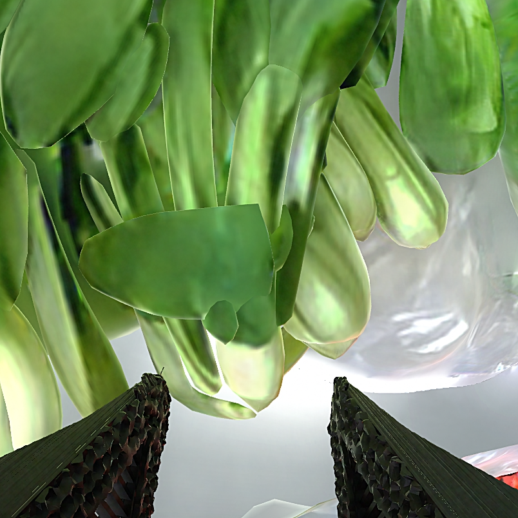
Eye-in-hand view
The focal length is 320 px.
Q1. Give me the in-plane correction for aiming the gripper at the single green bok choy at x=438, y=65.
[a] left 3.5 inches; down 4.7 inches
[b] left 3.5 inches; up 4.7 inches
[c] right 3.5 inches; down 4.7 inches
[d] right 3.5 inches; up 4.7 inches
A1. d

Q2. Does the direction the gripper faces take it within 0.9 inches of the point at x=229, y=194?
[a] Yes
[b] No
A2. b

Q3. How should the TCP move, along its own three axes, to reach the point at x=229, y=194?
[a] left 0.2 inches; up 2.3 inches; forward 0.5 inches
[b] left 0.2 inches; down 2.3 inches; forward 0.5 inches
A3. a

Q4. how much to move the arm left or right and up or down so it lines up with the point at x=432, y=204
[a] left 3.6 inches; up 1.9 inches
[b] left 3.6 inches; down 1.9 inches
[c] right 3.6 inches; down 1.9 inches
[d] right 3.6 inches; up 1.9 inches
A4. d

